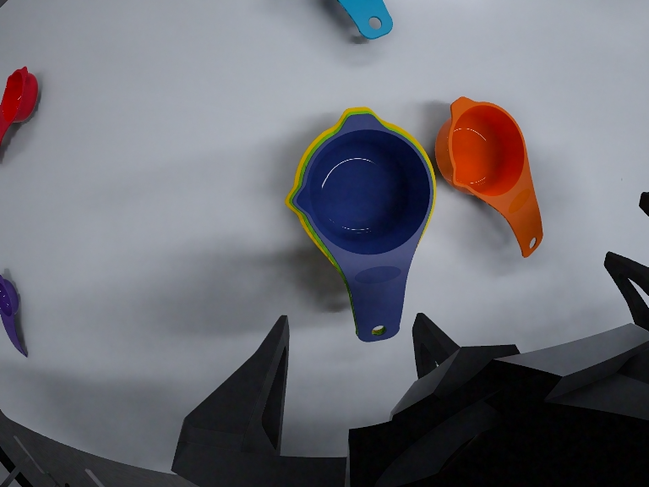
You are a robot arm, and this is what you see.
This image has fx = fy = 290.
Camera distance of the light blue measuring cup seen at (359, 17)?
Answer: Maybe 164 mm.
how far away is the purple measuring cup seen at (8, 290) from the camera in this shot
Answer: Roughly 198 mm.
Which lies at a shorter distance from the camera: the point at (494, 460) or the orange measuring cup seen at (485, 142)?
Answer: The point at (494, 460).
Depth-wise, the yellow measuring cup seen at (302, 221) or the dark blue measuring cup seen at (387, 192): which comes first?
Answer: The nearer one is the yellow measuring cup.
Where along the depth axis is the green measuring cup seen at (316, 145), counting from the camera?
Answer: Close to 154 mm.
